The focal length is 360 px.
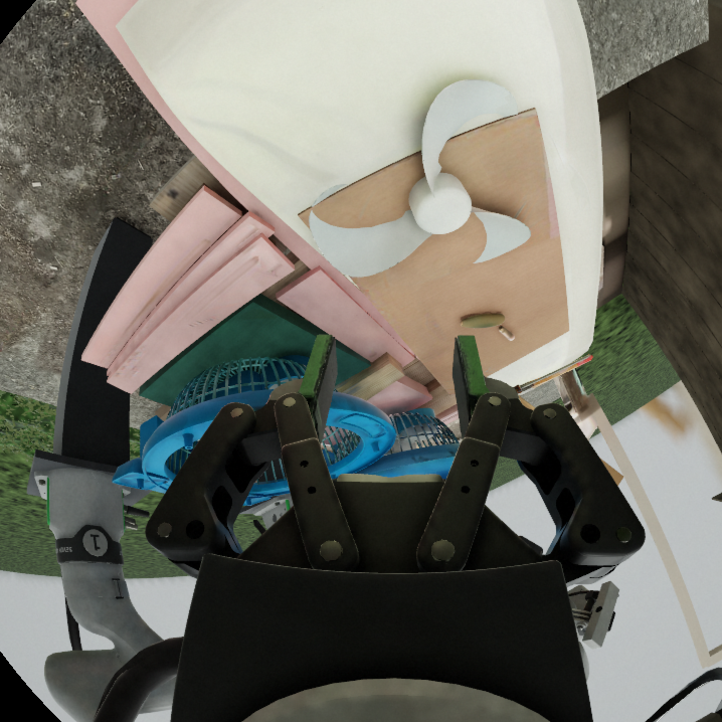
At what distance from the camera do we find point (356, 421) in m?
0.331

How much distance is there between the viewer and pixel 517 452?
0.373 feet

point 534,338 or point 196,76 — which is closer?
point 196,76

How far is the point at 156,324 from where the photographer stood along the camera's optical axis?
0.323m

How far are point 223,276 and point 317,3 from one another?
8.79 inches

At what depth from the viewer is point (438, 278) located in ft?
1.039

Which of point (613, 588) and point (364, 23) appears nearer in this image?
point (364, 23)

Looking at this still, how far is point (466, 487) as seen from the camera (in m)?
0.086

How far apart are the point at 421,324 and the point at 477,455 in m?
0.296

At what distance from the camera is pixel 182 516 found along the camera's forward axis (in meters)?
0.087

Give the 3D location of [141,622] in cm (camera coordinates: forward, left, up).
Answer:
(37.6, 35.6, -39.4)

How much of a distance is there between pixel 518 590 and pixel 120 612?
1.981ft

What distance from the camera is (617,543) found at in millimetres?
66

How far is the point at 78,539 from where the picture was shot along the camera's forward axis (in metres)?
0.372

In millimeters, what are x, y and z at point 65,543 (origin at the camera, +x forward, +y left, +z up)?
(360, 453, -268)

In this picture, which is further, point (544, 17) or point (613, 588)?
point (613, 588)

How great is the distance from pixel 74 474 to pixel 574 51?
75.2cm
